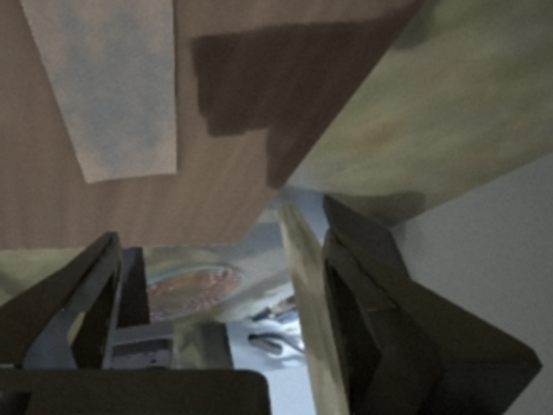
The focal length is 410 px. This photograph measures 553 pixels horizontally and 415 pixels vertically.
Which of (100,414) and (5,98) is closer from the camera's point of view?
(100,414)

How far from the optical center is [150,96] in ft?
0.73

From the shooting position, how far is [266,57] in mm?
229

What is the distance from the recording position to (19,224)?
29.7 centimetres

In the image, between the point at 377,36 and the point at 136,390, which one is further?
the point at 377,36

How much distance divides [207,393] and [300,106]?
21.9 cm

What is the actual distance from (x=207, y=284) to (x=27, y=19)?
3.784 feet

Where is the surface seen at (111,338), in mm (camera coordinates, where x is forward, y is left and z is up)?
(139, 59, -47)

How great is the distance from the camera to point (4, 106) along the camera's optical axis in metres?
0.20

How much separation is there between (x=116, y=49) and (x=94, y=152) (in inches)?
3.11

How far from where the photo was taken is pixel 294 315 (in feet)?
6.00

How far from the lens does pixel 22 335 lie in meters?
0.08

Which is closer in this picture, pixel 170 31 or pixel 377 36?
pixel 170 31

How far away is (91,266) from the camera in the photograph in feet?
0.39

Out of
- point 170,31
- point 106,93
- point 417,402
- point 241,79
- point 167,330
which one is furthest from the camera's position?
point 167,330

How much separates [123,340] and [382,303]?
0.28m

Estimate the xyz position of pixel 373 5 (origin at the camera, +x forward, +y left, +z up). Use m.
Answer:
(0.221, -0.047, 0.101)

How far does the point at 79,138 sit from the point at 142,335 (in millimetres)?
182

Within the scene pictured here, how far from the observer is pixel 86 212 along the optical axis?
1.011ft

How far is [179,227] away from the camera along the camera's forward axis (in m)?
0.37

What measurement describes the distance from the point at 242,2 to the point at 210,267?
99.9 centimetres

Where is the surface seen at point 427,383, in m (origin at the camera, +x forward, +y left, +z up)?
(0.098, -0.033, -0.039)

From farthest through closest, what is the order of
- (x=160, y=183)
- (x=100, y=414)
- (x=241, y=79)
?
(x=160, y=183)
(x=241, y=79)
(x=100, y=414)
